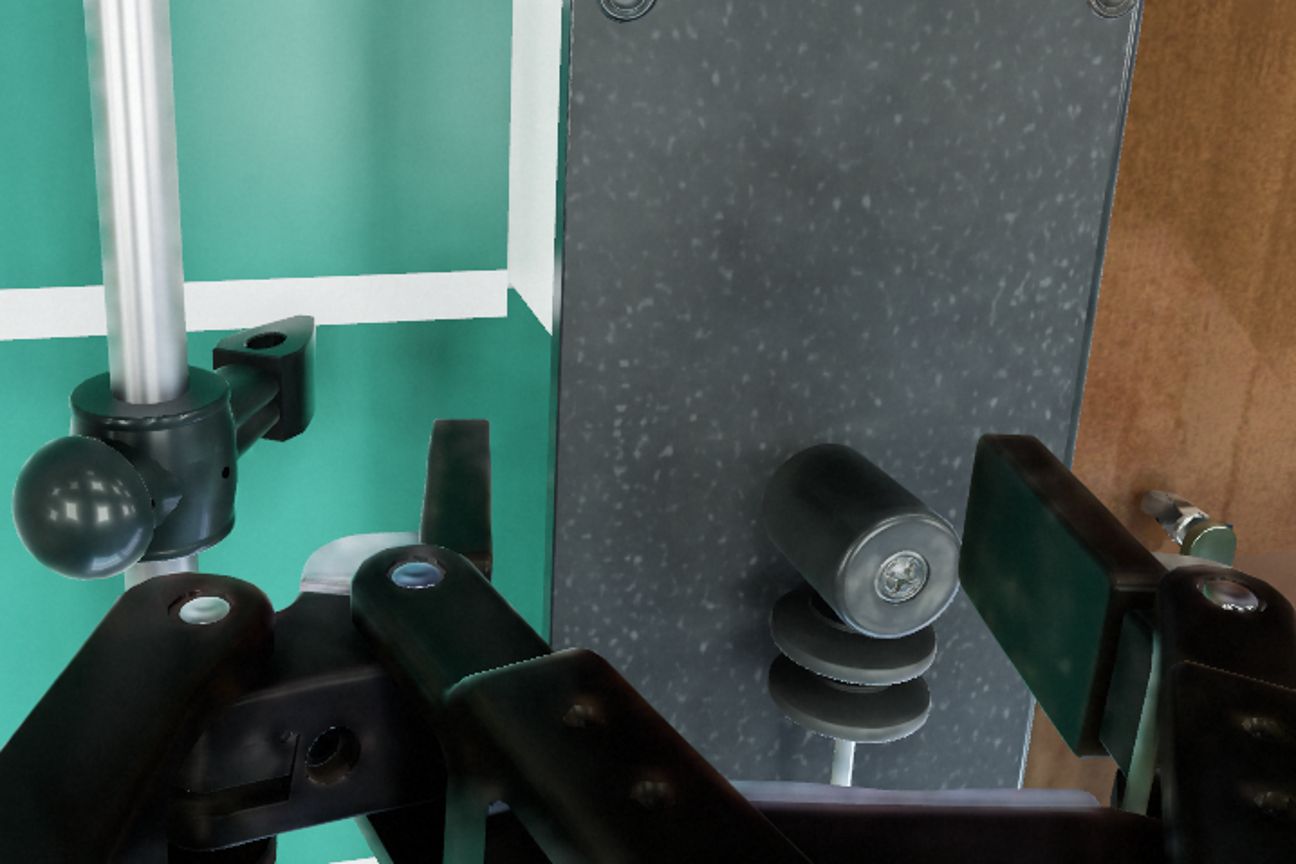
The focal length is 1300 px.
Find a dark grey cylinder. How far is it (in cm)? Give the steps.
Location: (890, 592)
Endpoints: (786, 461), (939, 614)
Size in the image = sqrt((939 - 786)**2 + (614 - 461)**2) = 216 px
Real size ~ 4.1 cm
Depth = focal length * real size / size in the image = 1300 * 4.1 / 216 = 24.7 cm
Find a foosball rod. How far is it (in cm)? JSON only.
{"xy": [154, 422], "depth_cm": 25.8}
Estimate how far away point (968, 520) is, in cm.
16.6
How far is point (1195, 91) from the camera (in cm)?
124.5
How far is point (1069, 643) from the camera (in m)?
0.138
